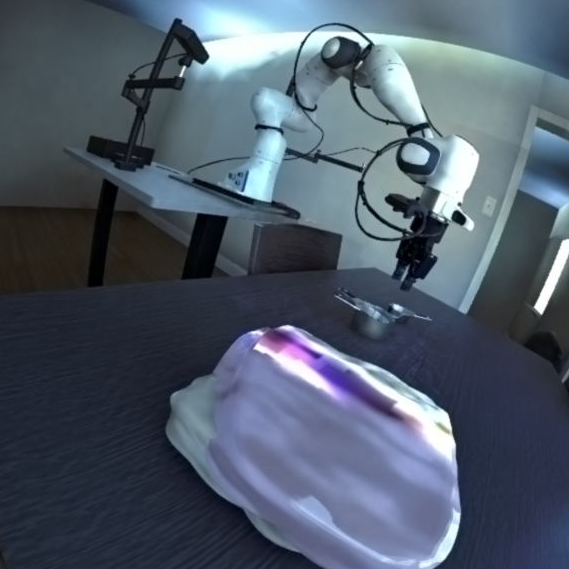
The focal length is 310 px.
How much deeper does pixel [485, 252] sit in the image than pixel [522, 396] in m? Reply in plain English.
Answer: Around 1.084 metres deeper.
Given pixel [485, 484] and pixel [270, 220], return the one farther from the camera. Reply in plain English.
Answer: Farther: pixel [270, 220]
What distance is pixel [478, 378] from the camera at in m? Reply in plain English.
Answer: 0.572 metres, roughly.
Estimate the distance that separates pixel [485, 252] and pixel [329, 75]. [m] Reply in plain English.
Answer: Best guess: 1.439 metres.
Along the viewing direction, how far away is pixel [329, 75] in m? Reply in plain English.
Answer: Looks like 0.802 metres.
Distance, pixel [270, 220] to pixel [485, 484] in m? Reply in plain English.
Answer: Just about 0.927 metres.
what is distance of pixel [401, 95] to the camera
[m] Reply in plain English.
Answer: That's 0.623 metres.
